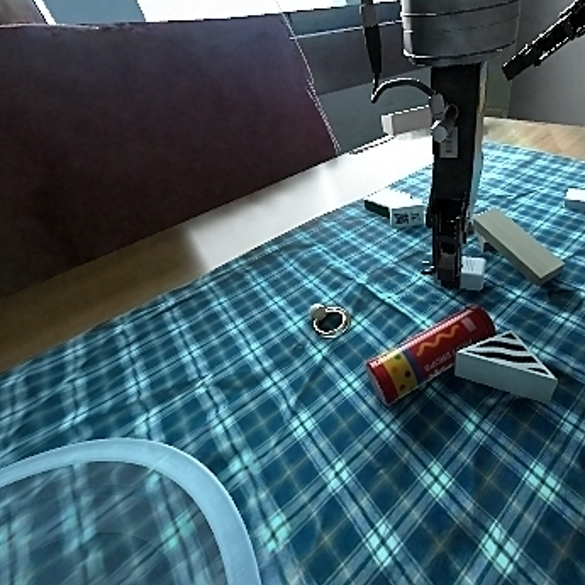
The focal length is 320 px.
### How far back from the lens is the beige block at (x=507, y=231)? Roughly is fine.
roughly 0.24m

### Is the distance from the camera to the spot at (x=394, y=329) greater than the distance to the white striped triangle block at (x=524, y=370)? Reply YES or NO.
YES

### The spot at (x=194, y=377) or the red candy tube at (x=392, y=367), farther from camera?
the spot at (x=194, y=377)

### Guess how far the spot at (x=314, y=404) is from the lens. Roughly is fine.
roughly 0.22m

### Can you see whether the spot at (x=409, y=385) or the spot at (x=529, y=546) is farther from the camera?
the spot at (x=409, y=385)

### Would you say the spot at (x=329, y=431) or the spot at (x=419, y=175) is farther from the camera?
the spot at (x=419, y=175)

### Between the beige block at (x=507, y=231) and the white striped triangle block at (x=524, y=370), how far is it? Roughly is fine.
roughly 0.15m

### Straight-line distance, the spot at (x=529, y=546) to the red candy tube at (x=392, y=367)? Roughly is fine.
roughly 0.10m

